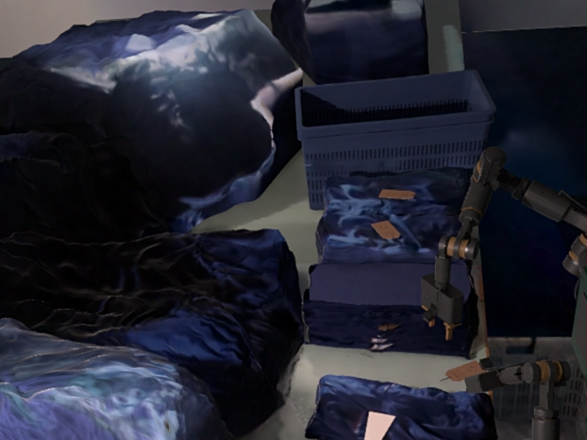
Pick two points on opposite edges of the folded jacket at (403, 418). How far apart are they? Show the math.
Physical size ~ 49.1 cm
Endpoints: (315, 405), (497, 432)
Size in pixels = sqrt((497 - 315)**2 + (432 - 405)**2) = 184 px
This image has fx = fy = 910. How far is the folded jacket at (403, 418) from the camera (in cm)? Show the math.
Distance from the camera = focal length * physical size / size in pixels = 910 * 49.1 / 184 = 242.8 cm
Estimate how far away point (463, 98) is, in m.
3.75
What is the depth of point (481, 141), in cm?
341.3
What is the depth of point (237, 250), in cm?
311.7
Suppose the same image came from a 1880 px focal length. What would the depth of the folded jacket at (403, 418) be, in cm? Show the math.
Distance from the camera = focal length * physical size / size in pixels = 1880 * 49.1 / 184 = 501.7 cm
